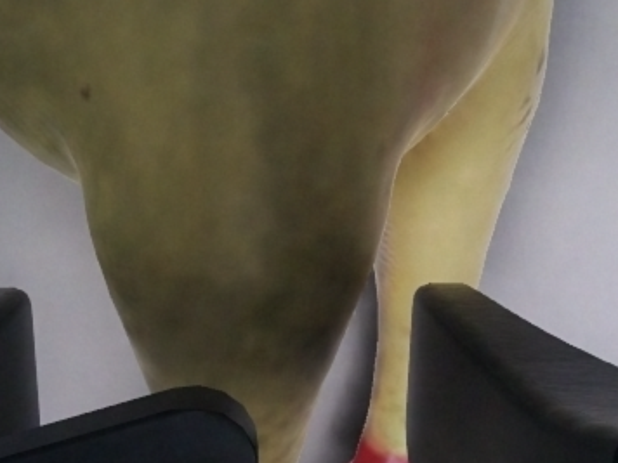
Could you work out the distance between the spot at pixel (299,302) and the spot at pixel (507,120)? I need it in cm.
5.5 centimeters.
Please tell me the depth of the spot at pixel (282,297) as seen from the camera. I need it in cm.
11.1 centimeters.
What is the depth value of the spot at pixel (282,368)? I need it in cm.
11.9 centimeters.
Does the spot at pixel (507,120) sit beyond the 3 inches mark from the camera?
Yes.
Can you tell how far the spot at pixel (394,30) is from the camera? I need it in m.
0.108 meters.
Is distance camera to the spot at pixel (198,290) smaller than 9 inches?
Yes.
